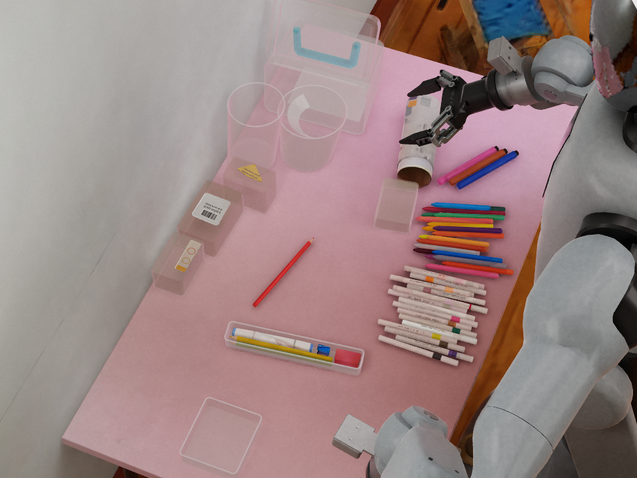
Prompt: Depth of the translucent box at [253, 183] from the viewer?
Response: 247 cm from the camera.

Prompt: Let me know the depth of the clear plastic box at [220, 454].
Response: Roughly 225 cm.

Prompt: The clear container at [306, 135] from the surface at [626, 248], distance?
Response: Looks like 93 cm.

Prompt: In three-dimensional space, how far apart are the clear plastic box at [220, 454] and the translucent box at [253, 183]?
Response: Around 48 cm.

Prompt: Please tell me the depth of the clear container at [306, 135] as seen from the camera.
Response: Estimated at 248 cm.

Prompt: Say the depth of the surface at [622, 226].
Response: Roughly 164 cm.

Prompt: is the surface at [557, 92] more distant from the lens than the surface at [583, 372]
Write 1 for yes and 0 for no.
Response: 1

